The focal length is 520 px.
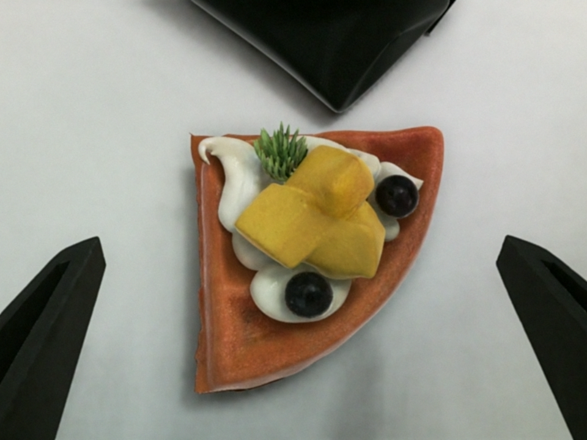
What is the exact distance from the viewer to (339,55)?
18.3cm

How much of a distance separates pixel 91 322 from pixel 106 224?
0.119ft

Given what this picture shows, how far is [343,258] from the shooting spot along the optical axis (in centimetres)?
13.8

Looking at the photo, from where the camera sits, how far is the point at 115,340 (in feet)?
0.603

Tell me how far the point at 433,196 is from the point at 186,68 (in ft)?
0.360

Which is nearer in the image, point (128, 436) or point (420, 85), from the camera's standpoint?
point (128, 436)

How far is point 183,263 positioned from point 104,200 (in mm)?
39

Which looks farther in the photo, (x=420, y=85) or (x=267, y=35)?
(x=420, y=85)

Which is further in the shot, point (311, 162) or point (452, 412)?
point (452, 412)

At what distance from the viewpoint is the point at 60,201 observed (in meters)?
0.192

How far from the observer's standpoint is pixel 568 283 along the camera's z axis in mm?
110

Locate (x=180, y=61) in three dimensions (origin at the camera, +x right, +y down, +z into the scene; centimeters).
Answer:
(-4.5, -6.3, 20.4)

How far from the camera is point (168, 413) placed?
0.180 m

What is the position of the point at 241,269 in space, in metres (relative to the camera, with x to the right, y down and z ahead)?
(-0.016, 0.015, 0.159)

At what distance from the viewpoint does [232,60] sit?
0.673 ft

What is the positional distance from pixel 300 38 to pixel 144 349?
0.124 m

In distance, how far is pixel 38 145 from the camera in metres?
0.195
